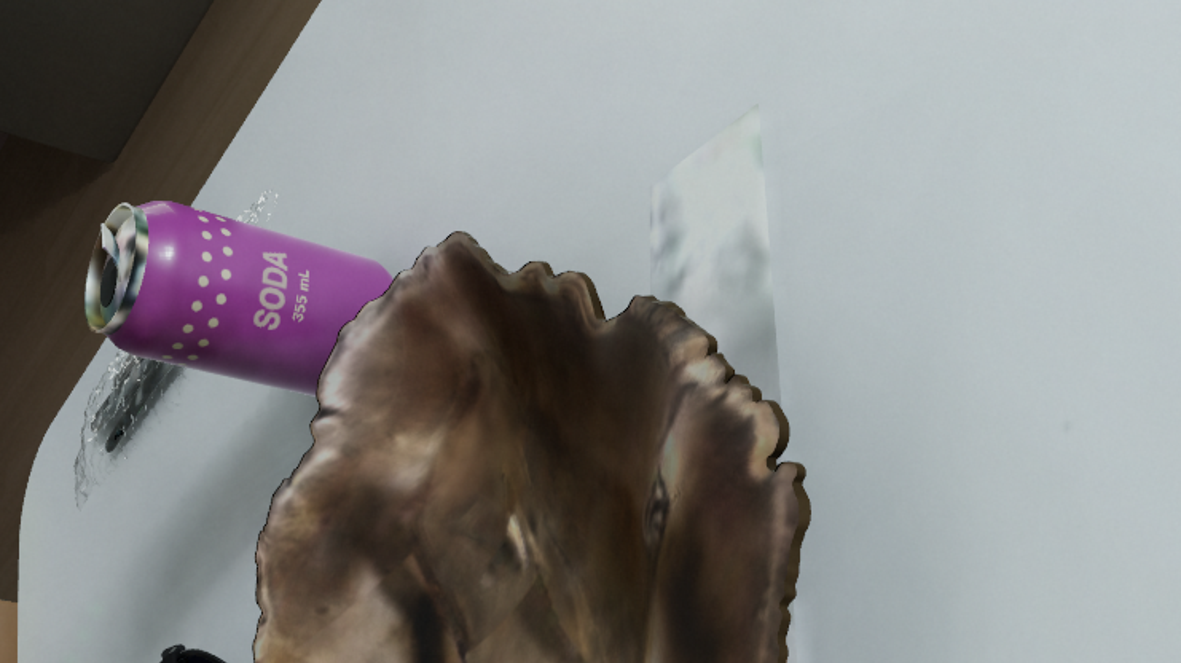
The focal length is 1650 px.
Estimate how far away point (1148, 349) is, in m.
0.405
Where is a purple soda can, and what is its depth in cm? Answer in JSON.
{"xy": [188, 286], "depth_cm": 66.1}
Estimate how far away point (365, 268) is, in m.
0.717
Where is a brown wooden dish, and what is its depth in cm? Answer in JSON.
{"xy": [512, 539], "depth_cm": 60.0}
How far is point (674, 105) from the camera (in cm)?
58.7
